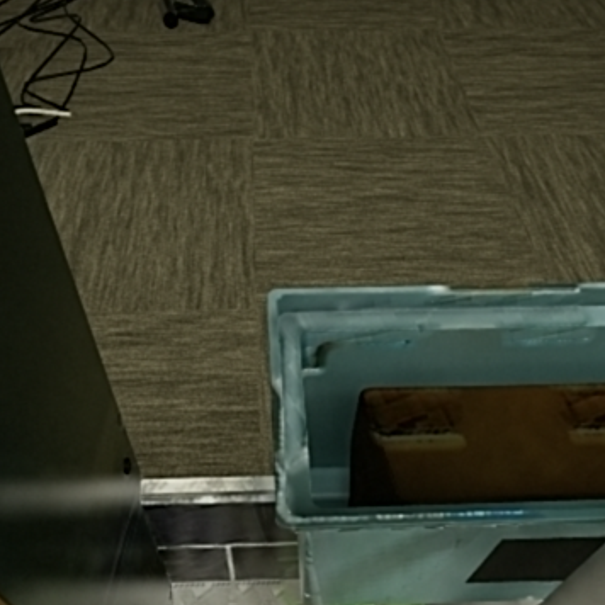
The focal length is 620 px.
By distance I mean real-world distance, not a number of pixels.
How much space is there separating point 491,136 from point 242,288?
0.84 m

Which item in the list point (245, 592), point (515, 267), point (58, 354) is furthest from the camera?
point (515, 267)

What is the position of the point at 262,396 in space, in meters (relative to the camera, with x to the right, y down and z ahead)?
(-0.072, 0.171, 1.089)

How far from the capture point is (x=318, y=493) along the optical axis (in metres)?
0.25

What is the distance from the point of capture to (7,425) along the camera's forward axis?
11.9cm

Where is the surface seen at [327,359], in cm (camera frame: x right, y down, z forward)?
(1.0, 2.3, 24.7)

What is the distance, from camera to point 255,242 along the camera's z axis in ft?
4.53

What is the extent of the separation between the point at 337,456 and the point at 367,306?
3.75 inches

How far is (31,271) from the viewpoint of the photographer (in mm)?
139

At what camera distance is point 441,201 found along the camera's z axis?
150.6 centimetres

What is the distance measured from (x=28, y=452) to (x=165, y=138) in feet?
5.29

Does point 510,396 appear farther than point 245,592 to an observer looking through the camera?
No

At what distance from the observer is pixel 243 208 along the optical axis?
1.46m

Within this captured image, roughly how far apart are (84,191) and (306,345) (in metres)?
1.38

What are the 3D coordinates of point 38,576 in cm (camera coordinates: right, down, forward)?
(-6.0, 6.2, 12.9)

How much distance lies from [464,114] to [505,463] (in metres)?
1.70

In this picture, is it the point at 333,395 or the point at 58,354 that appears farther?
the point at 333,395

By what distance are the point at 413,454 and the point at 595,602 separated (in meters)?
0.07

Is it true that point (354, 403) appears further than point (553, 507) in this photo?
Yes

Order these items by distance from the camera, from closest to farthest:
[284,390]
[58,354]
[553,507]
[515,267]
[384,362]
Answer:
[58,354]
[553,507]
[284,390]
[384,362]
[515,267]

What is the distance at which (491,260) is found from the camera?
1368mm

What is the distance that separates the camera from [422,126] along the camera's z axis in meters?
1.73

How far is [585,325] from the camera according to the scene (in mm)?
244
